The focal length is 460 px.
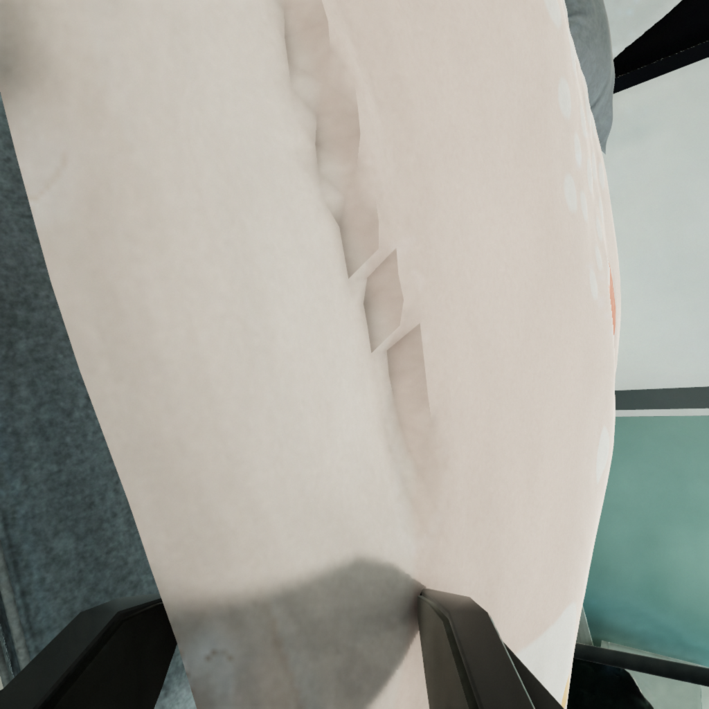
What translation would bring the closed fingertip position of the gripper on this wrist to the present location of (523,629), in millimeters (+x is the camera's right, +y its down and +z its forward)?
(62, 28, 35)

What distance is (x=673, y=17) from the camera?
3.813 feet

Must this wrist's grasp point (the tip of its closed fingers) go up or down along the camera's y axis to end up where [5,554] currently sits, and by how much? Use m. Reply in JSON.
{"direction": "down", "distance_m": 0.035}

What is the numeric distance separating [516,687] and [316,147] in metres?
0.091

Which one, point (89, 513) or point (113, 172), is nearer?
point (113, 172)

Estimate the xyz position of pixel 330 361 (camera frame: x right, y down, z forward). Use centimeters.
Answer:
(-0.5, 0.1, 9.0)

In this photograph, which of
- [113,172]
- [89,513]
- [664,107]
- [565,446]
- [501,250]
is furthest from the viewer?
[664,107]

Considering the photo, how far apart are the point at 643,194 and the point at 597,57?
1.778ft

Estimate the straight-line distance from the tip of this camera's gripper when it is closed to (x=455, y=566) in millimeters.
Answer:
37

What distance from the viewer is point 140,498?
0.068 m

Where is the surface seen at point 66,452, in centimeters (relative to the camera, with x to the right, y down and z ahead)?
(-14.0, 4.8, 22.2)

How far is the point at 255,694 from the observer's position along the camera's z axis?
0.255 feet

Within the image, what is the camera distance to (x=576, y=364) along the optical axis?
15.9 centimetres

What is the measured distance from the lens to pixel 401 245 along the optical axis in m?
0.096

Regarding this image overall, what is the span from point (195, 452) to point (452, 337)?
6.4cm

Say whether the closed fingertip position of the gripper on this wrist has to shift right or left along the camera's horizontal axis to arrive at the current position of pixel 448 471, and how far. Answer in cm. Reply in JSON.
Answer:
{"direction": "right", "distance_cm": 3.4}

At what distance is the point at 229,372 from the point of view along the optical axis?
0.072 meters

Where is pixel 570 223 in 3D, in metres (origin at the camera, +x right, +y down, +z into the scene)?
(0.074, -0.045, 0.156)

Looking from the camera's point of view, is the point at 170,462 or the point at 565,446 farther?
the point at 565,446

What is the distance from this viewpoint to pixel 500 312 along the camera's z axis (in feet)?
0.405

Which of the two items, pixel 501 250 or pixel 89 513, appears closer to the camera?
pixel 501 250

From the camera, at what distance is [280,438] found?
79 mm

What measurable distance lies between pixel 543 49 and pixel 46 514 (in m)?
0.272

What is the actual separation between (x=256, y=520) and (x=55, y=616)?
0.210m

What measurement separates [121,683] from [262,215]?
0.079 meters

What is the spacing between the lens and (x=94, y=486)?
0.754ft

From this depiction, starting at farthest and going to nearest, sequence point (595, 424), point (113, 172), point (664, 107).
point (664, 107), point (595, 424), point (113, 172)
